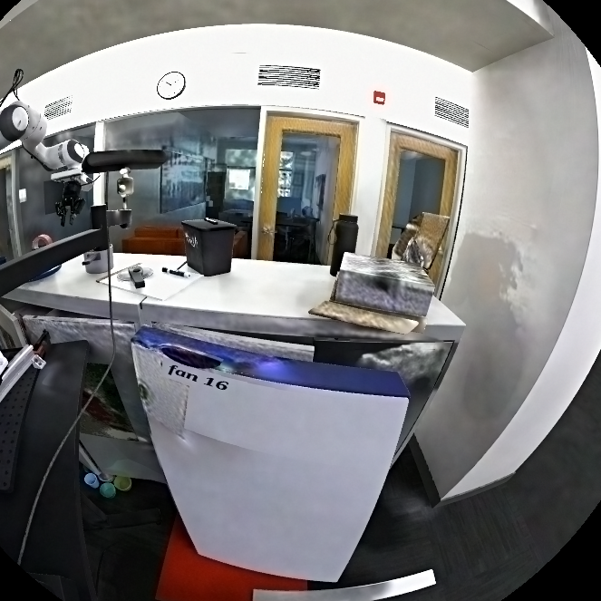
(1) dist the black cylindrical container at (343,241) to the box at (369,274), in millimeters?
Solution: 320 mm
(2) distance from camera to pixel (206,555), in millimeters?
Solution: 710 mm
(3) Would you say the box at (369,274) or the black cylindrical container at (343,241) is farther from the camera?
Solution: the black cylindrical container
(4) Say the depth of pixel (218,479). Give it in millimeters.
Solution: 571 mm
(5) Pixel (415,322) and the bin lid at (199,225): which of them is farther from the lens?
Solution: the bin lid at (199,225)
